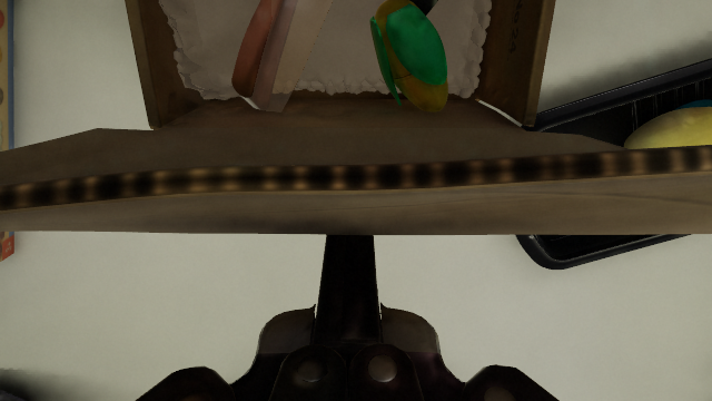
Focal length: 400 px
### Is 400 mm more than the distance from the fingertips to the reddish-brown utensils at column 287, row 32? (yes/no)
Yes

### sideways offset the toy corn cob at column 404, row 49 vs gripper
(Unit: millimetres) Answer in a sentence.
With respect to the gripper tips, the lateral displacement of the toy corn cob at column 404, row 49 is 33 mm to the right.

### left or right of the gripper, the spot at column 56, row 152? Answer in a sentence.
To reach the spot at column 56, row 152, the hand has to go left.

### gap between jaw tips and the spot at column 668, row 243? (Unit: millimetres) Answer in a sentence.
The straight-line distance between the gripper tips and the spot at column 668, row 243 is 431 mm.

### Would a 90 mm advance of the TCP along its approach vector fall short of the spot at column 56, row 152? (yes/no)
No

